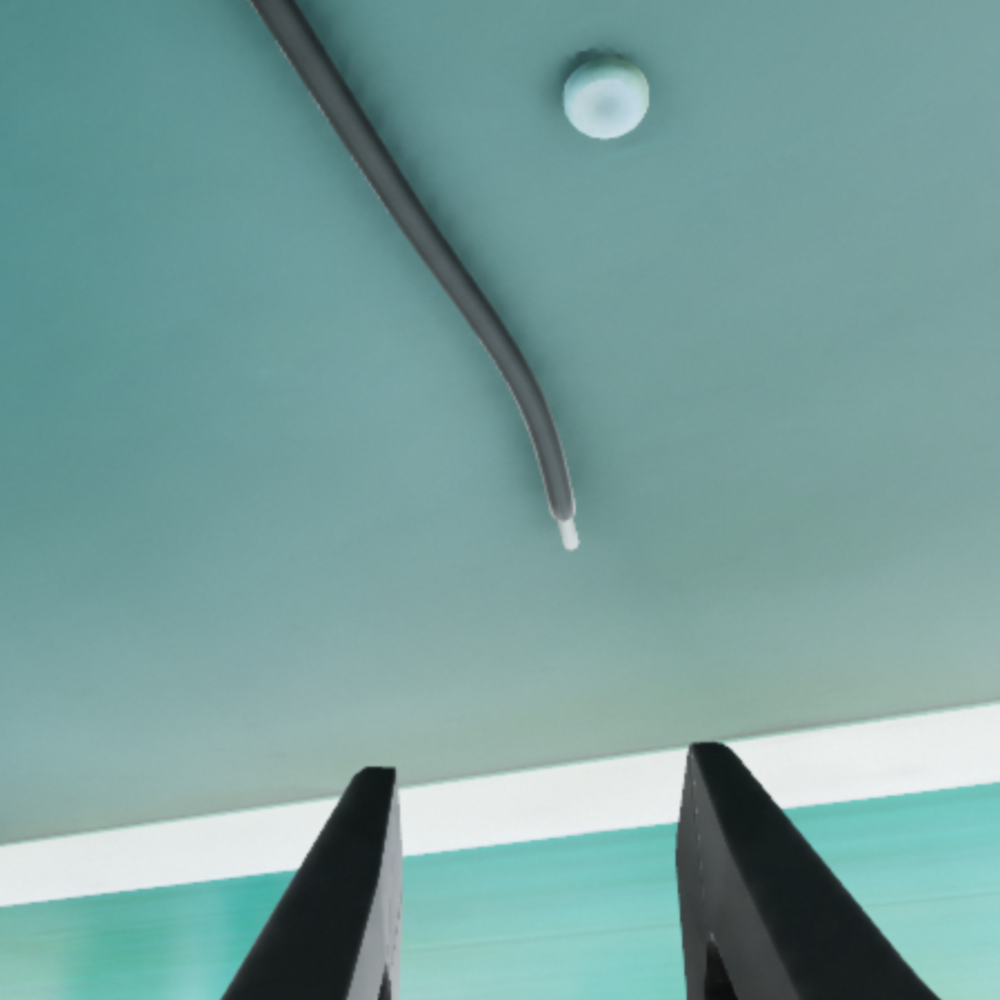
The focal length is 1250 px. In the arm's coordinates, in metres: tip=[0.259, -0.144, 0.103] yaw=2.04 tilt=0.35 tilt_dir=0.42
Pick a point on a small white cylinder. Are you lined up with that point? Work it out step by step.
Small white cylinder: pixel (598, 105)
Spot straight below the gripper: (537, 313)
Error right in the picture ≈ 0.004 m
Error up in the picture ≈ 0.029 m
Picture right, in the arm's axes = (cos(yaw), sin(yaw)) = (cos(2.04), sin(2.04)) = (-0.452, 0.892)
Picture up, in the arm's axes = (-sin(yaw), cos(yaw)) = (-0.892, -0.452)
Move = error right × picture right + error up × picture up = 0.004 × (-0.452, 0.892) + 0.029 × (-0.892, -0.452) = (-0.028, -0.010) m
Goal = tip + move = (0.259, -0.144) + (-0.028, -0.010) = (0.231, -0.154) m
Length of the move = √((-0.028)² + (-0.010)²) = 0.030 m
Lined up (within 0.02 m)? 0.030 ≥ 0.02, so no
